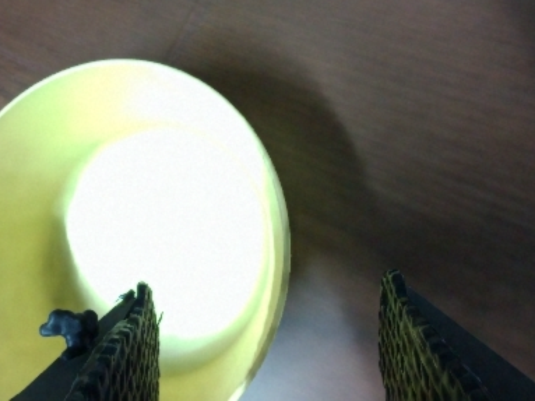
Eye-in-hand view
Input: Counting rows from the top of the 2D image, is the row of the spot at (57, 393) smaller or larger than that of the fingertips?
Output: Larger
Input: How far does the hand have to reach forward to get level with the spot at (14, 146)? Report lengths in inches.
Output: ~2.9 in
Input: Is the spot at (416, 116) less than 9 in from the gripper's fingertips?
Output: Yes
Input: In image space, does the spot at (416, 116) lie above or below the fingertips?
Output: Above
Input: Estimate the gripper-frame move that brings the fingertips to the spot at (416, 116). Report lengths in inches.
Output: Right 2.3 in, then up 0.7 in, then forward 3.2 in
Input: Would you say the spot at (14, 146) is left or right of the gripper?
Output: Left
